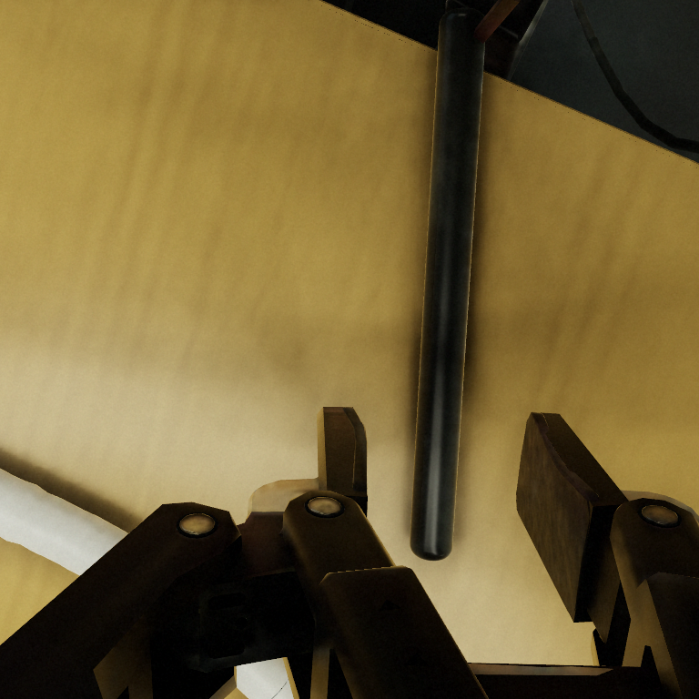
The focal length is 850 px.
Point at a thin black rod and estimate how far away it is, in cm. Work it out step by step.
Pixel: (440, 344)
Edge pixels: (431, 560), (463, 8)
Size in the image = sqrt((463 - 431)^2 + (560 - 8)^2) = 553 px
Actual size ≈ 12.1 cm
Distance = focal length * actual size / size in the image = 850 * 12.1 / 553 = 18.6 cm
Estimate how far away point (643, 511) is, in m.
0.12
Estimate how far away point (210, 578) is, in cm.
11.2
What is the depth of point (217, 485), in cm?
20.4
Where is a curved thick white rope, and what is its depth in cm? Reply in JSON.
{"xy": [67, 541], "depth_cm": 19.2}
